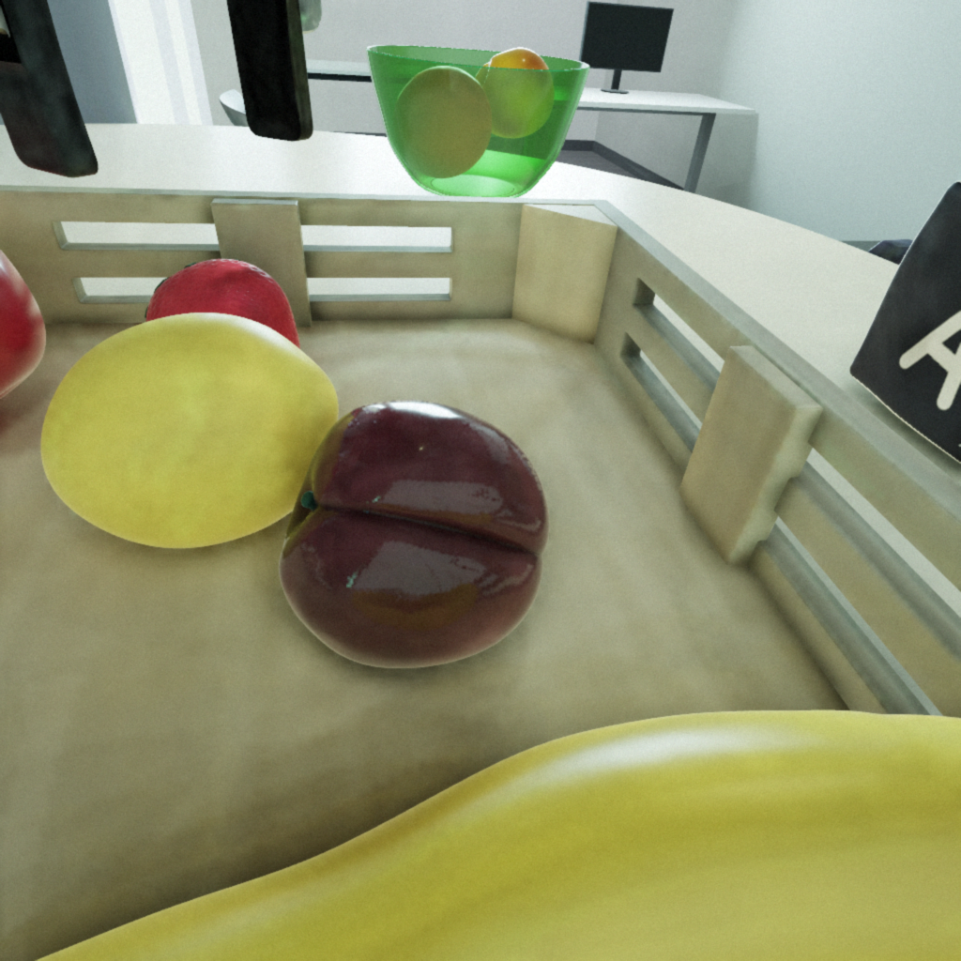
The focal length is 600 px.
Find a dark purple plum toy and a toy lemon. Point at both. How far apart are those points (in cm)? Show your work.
Dark purple plum toy: at (448, 491), depth ≈ 10.5 cm
Toy lemon: at (221, 430), depth ≈ 12.0 cm
Offset across the image ≈ 4.7 cm
Depth offset = 12.0 − 10.5 = 1.5 cm
Distance = √(offset across the image² + depth offset²) = √(4.7² + 1.5²) = 4.9 cm
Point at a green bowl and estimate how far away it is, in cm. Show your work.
Position in the image: (465, 143)
Edges: (382, 117), (568, 129)
Apparent size = √((568 − 382)² + (129 − 117)²) = 186 px
Physical size ≈ 12.7 cm
Distance = focal length × physical size / apparent size = 600 × 12.7 / 186 = 41.0 cm
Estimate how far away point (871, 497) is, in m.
0.118
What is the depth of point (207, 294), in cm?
18.6
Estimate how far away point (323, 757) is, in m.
0.111
